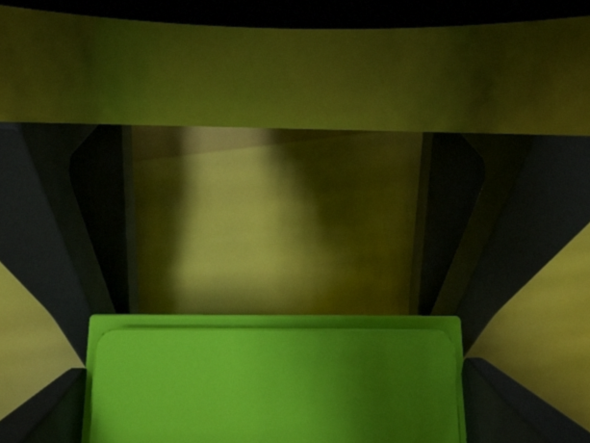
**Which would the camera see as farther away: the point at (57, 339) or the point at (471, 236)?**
The point at (57, 339)

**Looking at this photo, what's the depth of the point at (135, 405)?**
4.0 in

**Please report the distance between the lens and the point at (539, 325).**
6.5 in

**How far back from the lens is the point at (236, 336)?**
4.2 in

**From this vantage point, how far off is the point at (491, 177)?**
4.2 in

